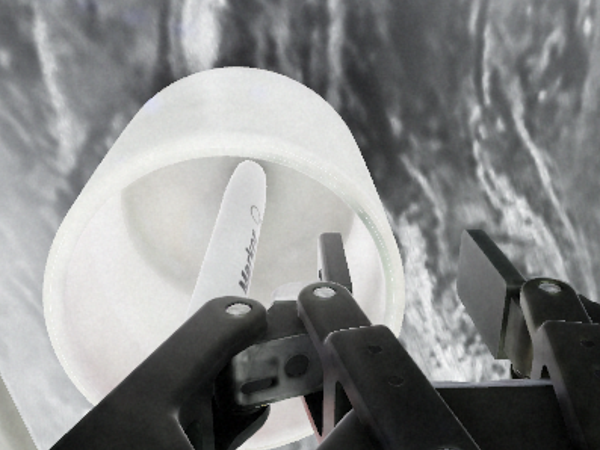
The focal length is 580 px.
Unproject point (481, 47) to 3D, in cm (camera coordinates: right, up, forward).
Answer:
(7.3, 7.2, 22.9)

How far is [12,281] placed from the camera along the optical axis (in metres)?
0.251

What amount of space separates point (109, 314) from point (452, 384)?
0.114m

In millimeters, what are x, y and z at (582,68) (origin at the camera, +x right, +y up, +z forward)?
(118, 65, 234)

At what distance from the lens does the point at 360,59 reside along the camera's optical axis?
227 millimetres

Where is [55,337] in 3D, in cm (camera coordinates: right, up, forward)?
(-5.9, -2.7, 14.3)

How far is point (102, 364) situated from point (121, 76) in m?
0.117

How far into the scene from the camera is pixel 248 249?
0.189 meters

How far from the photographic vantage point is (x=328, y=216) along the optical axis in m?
0.239

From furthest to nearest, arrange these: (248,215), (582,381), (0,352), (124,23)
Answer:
(0,352) → (124,23) → (248,215) → (582,381)

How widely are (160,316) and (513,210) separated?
0.514 ft

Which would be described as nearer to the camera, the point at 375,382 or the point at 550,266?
the point at 375,382

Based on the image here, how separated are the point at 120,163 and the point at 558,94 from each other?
0.615 ft

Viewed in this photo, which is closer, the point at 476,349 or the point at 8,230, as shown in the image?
the point at 8,230

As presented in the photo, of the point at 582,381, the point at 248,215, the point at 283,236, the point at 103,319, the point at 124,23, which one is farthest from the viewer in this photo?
the point at 283,236

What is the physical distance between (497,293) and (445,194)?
0.115 metres

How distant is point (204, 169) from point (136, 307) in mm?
61

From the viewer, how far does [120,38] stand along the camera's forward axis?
0.219 meters

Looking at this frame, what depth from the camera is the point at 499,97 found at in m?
0.236

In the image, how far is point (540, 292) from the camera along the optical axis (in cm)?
12.4

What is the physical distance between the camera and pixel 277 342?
0.118 m

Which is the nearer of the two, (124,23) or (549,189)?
(124,23)

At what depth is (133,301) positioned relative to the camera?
0.657 ft
